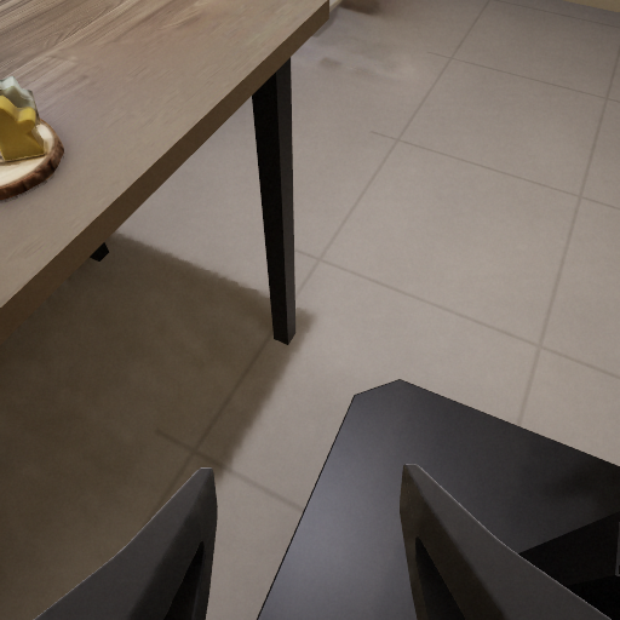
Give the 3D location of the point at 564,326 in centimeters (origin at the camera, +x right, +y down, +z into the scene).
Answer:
(64.1, 4.1, 121.3)

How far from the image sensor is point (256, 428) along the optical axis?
105.0 cm

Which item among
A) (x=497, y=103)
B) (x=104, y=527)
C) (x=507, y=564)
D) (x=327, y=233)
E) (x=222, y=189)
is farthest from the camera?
(x=497, y=103)

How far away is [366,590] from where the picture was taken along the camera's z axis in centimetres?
65.9

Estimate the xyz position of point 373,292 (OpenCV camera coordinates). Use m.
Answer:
(0.167, -0.046, 1.265)

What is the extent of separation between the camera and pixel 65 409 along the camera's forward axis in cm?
106.8

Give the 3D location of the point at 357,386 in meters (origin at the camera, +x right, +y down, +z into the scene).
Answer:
(0.110, 0.177, 1.110)

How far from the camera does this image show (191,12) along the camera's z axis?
1.882 ft

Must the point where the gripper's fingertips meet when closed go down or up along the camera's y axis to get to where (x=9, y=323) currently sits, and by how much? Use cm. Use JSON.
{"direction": "up", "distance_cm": 3.0}

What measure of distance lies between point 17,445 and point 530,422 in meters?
1.11

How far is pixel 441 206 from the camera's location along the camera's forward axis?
1.45 meters

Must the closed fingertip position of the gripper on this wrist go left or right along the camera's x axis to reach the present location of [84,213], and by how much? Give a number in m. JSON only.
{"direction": "left", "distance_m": 0.178}

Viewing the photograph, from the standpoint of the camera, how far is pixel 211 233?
4.520 feet

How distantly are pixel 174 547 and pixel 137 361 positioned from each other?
1134mm

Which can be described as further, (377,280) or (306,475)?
(377,280)

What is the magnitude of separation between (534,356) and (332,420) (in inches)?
20.43

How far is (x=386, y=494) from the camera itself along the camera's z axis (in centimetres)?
73.1

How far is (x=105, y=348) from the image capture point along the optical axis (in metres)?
1.16

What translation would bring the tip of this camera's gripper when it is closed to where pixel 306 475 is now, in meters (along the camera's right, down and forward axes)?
(-0.006, 0.301, 0.885)

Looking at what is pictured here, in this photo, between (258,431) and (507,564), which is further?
(258,431)

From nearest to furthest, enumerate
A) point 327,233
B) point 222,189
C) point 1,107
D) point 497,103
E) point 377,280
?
point 1,107, point 377,280, point 327,233, point 222,189, point 497,103

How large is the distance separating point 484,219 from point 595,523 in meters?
1.13

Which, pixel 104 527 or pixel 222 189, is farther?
pixel 222 189

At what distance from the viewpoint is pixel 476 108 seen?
5.730ft

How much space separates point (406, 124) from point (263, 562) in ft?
4.70

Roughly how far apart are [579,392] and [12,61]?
3.932 ft

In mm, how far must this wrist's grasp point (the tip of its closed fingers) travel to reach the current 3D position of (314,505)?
661
